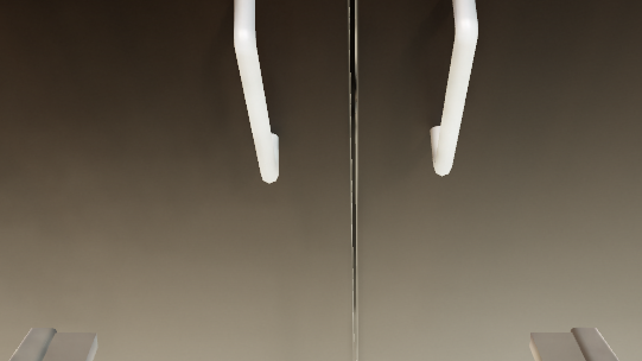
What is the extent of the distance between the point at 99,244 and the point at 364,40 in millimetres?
275

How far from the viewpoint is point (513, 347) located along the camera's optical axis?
0.862 metres

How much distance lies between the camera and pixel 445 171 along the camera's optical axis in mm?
470

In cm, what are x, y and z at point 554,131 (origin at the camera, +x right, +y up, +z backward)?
(11.9, 2.5, -49.3)

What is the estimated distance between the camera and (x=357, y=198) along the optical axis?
56.2 cm

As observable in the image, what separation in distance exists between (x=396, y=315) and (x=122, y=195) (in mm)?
296

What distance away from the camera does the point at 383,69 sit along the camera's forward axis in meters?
0.434

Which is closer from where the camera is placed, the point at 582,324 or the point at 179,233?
the point at 179,233

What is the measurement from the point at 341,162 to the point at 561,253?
0.212 m

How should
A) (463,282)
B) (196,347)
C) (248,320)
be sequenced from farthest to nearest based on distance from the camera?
(196,347) > (248,320) > (463,282)

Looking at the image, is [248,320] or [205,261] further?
[248,320]

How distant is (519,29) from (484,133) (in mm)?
94

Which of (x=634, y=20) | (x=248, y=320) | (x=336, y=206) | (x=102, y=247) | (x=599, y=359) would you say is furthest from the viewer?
(x=248, y=320)

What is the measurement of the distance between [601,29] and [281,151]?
175 millimetres

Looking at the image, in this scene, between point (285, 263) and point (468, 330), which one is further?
point (468, 330)

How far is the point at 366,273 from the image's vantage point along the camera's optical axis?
677 mm

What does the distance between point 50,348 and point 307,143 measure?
0.332 m

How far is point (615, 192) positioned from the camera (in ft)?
1.852

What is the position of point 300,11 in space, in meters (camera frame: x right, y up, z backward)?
(-0.008, 0.069, -0.391)

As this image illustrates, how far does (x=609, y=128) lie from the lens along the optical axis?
49.2 cm

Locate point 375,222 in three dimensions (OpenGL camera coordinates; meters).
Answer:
(0.034, -0.026, -0.594)

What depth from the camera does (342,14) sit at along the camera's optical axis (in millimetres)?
394

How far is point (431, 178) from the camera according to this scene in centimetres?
53.9
